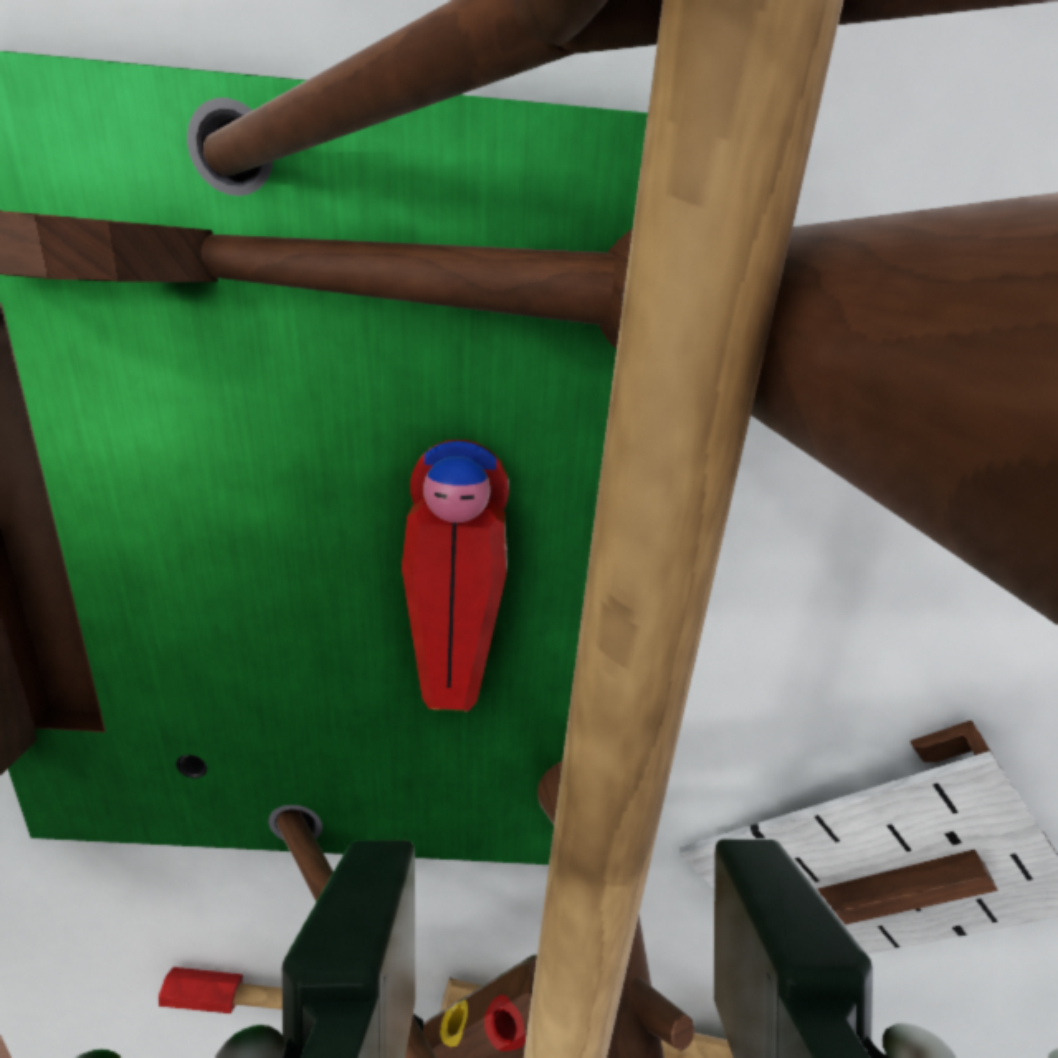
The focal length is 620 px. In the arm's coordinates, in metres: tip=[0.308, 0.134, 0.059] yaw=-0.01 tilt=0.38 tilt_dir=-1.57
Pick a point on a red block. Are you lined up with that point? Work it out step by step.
Red block: at (200, 994)
Going straight down, the gripper lands at: (540, 502)
Error right in the picture ≈ -0.151 m
Error up in the picture ≈ -0.238 m
Picture right, in the arm's axes = (cos(yaw), sin(yaw)) = (cos(-0.01), sin(-0.01)) = (1.000, -0.010)
Picture up, in the arm's axes = (-sin(yaw), cos(yaw)) = (0.010, 1.000)
Move = error right × picture right + error up × picture up = -0.151 × (1.000, -0.010) + (-0.238) × (0.010, 1.000) = (-0.153, -0.236) m
New position = tip + move = (0.308, 0.134) + (-0.153, -0.236) = (0.155, -0.102) m
Length of the move = √((-0.153)² + (-0.236)²) = 0.281 m
Lined up (within 0.02 m)? 0.281 ≥ 0.02, so no
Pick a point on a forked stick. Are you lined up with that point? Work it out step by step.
Forked stick: at (371, 81)
Going straight down, the gripper lands at: (540, 502)
Error right in the picture ≈ -0.026 m
Error up in the picture ≈ 0.089 m
Picture right, in the arm's axes = (cos(yaw), sin(yaw)) = (cos(-0.01), sin(-0.01)) = (1.000, -0.010)
Picture up, in the arm's axes = (-sin(yaw), cos(yaw)) = (0.010, 1.000)
Move = error right × picture right + error up × picture up = -0.026 × (1.000, -0.010) + 0.089 × (0.010, 1.000) = (-0.025, 0.089) m
New position = tip + move = (0.308, 0.134) + (-0.025, 0.089) = (0.283, 0.223) m
Length of the move = √((-0.025)² + 0.089²) = 0.092 m
Lined up (within 0.02 m)? 0.092 ≥ 0.02, so no
